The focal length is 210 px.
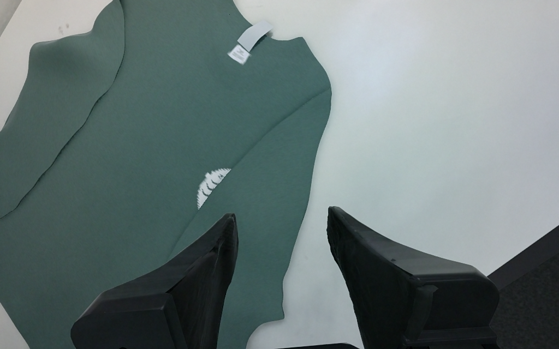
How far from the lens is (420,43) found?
0.739 ft

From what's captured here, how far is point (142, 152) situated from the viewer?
1.008 feet

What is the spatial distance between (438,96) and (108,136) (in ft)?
1.479

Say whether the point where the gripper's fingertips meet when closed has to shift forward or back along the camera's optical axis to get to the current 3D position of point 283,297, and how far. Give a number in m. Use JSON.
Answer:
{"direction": "forward", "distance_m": 0.140}

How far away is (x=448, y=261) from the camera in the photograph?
58 mm

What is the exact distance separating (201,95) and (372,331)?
0.303 metres

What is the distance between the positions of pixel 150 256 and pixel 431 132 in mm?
397

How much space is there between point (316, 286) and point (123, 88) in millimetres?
396

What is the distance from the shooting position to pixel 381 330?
61mm

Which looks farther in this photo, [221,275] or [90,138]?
[90,138]

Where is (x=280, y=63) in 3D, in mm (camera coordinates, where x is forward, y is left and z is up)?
(257, -1, 139)

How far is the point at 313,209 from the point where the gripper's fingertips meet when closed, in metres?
0.138

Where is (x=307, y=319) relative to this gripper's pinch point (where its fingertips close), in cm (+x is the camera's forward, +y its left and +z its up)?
(13.3, -3.1, -15.0)

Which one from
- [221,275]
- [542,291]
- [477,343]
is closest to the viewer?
[477,343]

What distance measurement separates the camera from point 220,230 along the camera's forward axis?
3.65 inches

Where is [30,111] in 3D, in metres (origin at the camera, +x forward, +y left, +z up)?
(0.353, 0.428, 0.108)

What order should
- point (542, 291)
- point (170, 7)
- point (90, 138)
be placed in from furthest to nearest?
point (542, 291)
point (90, 138)
point (170, 7)

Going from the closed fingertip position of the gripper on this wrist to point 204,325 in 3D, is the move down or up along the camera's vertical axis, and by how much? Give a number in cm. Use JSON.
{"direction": "down", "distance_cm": 2.3}

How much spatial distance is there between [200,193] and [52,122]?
29.8cm

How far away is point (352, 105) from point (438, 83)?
0.293 feet

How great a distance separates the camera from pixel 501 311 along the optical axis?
31.87 inches

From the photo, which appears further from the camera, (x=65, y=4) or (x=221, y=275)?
(x=65, y=4)

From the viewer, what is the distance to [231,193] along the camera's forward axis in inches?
10.37

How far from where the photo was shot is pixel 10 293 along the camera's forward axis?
372mm

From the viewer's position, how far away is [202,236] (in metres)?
0.088

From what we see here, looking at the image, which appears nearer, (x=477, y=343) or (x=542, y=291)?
(x=477, y=343)

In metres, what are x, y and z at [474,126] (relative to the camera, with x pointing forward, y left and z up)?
(0.213, -0.201, 0.050)
